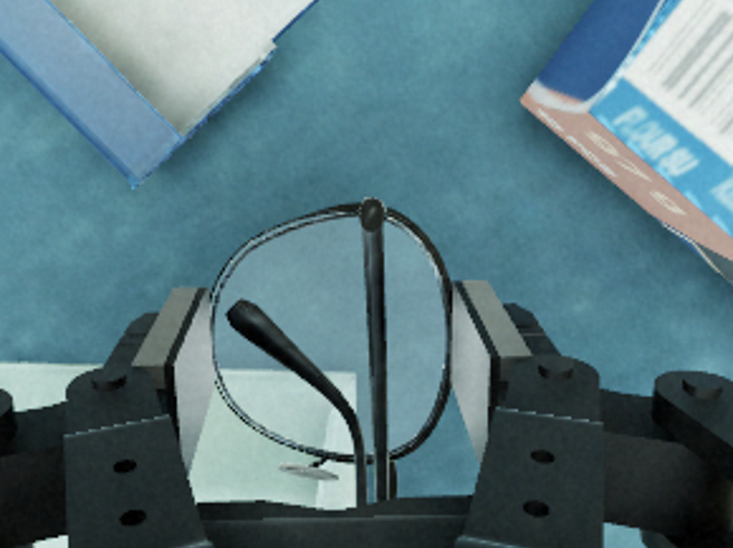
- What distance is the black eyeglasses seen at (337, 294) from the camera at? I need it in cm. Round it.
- 15 cm.
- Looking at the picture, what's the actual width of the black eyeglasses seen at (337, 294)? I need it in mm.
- 48 mm.
